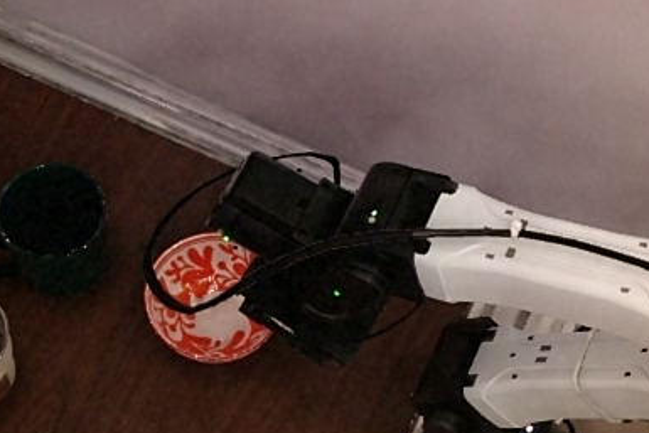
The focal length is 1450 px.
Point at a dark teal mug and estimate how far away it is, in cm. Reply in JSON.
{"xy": [73, 245], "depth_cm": 125.2}
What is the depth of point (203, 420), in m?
1.208
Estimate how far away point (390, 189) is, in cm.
92.0
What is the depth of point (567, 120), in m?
1.140
